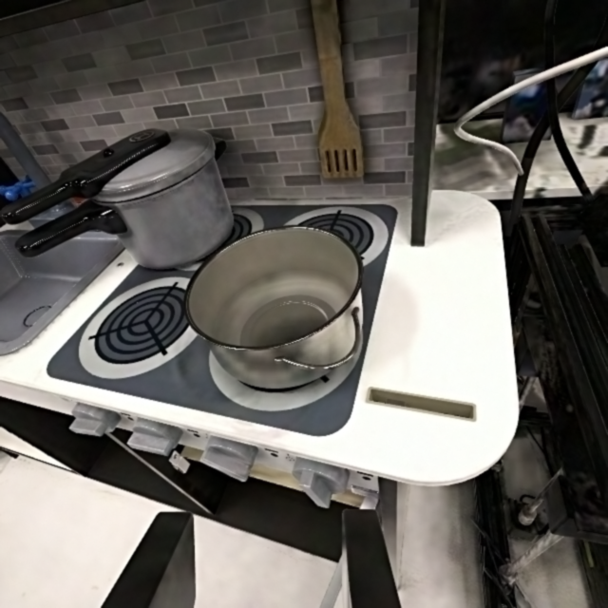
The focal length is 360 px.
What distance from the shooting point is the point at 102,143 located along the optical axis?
450 millimetres

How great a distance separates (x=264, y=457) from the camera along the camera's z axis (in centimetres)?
28.6

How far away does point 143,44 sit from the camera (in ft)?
1.139

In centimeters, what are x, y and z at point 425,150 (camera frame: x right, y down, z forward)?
(8.8, -11.1, 25.8)

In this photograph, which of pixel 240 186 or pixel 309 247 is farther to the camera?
pixel 240 186

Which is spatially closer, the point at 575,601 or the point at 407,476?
the point at 407,476

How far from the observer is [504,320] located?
245 millimetres

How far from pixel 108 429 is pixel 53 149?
1.290 ft

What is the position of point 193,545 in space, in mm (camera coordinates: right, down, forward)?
(-23, 51, 75)

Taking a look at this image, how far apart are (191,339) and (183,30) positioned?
284mm

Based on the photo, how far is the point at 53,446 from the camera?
63.5 centimetres

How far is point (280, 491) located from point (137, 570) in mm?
623

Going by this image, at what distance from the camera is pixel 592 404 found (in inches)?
9.17

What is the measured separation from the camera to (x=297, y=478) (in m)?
0.256

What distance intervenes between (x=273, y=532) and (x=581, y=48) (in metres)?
0.842

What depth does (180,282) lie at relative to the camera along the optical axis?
0.346m

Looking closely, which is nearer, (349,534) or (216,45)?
(349,534)

